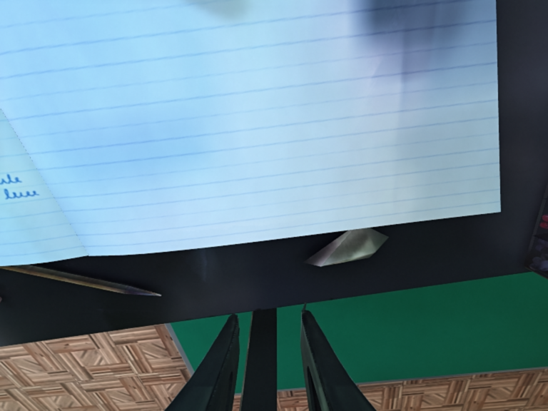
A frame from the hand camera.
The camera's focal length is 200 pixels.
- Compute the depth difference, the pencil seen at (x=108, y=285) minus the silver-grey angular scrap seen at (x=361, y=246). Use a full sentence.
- The depth gap between the silver-grey angular scrap seen at (x=361, y=246) and the farther pencil seen at (x=108, y=285) is 0.023 metres.
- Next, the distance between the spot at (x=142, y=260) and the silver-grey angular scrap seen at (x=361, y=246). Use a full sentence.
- Going straight from the spot at (x=142, y=260) to the silver-grey angular scrap seen at (x=361, y=246) covers 0.172 metres.
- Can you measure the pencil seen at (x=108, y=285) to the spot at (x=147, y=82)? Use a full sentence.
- A string stretched from the pencil seen at (x=108, y=285) to the spot at (x=147, y=82) would measure 0.167 metres.
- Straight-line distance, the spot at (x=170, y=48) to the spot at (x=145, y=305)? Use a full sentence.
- The distance separating the spot at (x=170, y=48) and the spot at (x=145, y=305) is roughly 0.200 metres.
